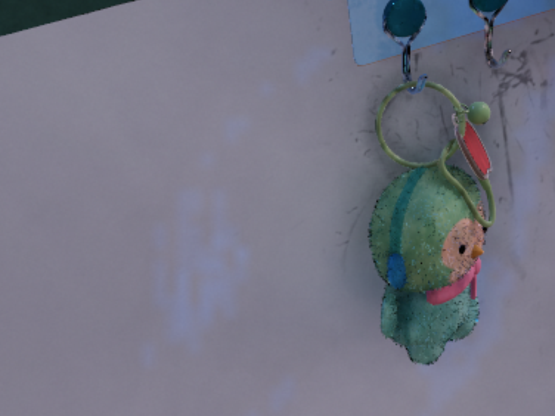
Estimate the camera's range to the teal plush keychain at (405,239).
The distance from the camera to the teal plush keychain at (405,239) is 49.8 cm.
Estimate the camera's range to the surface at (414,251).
The distance from the camera to the surface at (414,251) is 49.8 cm.
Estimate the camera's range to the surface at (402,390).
The distance from the camera to the surface at (402,390) is 61.5 cm.
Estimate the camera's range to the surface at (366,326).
The distance from the camera to the surface at (366,326) is 58.4 cm.
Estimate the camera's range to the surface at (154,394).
The distance from the camera to the surface at (154,394) is 55.6 cm.
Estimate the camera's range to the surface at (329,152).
The distance from the camera to the surface at (329,152) is 52.5 cm.
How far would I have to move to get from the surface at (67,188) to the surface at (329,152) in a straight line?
Going straight from the surface at (67,188) to the surface at (329,152) covers 13.1 cm.
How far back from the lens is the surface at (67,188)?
The camera is separated from the surface at (67,188) by 48.5 cm.
